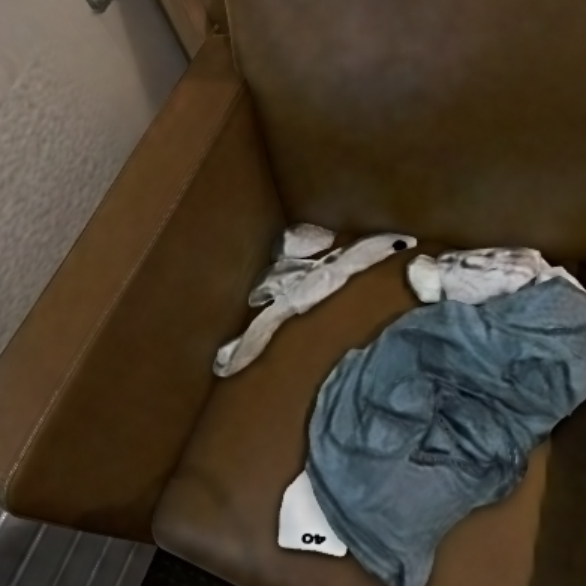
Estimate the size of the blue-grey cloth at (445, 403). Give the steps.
Physical size ≈ 36.6 cm
Edges: (332, 530), (560, 275)
Size in the image = sqrt((560 - 332)^2 + (530 - 275)^2) = 342 px
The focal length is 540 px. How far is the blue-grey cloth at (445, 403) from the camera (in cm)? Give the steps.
Depth = focal length * physical size / size in the image = 540 * 36.6 / 342 = 57.8 cm
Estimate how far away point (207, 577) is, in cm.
105.4
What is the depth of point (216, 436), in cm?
72.0
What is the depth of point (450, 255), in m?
0.73
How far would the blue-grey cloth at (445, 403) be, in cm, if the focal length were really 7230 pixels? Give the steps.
Depth = focal length * physical size / size in the image = 7230 * 36.6 / 342 = 773.7 cm
